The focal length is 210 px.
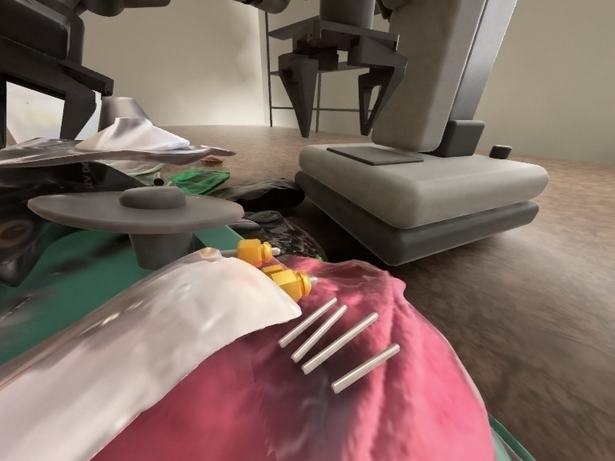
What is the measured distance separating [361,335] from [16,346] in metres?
0.18

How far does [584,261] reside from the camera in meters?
0.51

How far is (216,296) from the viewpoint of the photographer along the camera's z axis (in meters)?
0.07

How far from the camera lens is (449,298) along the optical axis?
391mm

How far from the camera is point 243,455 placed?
0.06 metres

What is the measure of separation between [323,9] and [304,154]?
0.43 metres

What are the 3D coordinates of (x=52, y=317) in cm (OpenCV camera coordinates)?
(-15.1, 5.1, 12.5)

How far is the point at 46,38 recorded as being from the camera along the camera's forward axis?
0.452ft

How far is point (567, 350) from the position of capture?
31.2 cm

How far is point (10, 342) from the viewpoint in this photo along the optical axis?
0.365 ft

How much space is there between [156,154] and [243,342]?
10.2 cm

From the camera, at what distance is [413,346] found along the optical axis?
9.7 cm

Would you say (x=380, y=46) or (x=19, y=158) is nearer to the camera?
(x=19, y=158)

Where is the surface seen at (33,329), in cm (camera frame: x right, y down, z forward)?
(-15.3, 5.5, 11.8)

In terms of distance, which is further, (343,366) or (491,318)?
(491,318)

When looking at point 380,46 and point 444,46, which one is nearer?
point 380,46

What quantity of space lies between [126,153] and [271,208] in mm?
593
